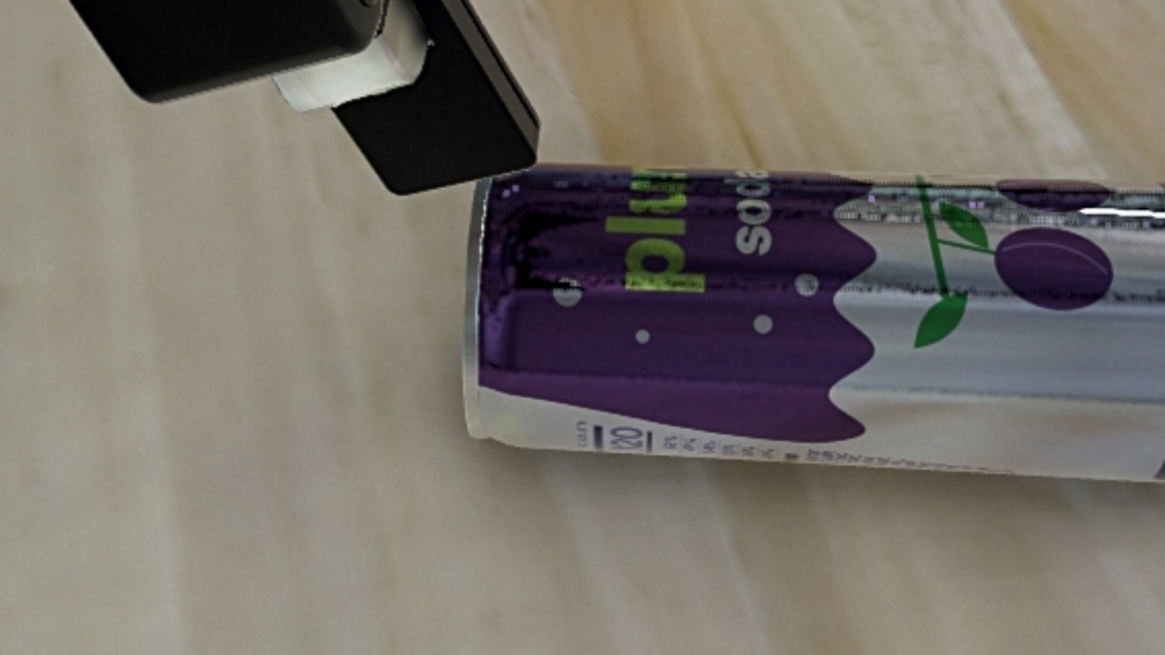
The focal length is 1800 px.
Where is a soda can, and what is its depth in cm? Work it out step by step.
Location: (873, 353)
Opposite edges: (829, 463), (838, 171)
Apparent size = sqrt((838 - 829)^2 + (463 - 171)^2) = 292 px
Physical size ≈ 5.1 cm
Depth = focal length * physical size / apparent size = 1800 * 5.1 / 292 = 31.4 cm
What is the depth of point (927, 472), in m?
0.335
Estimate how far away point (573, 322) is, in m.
0.307
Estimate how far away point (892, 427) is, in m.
0.306
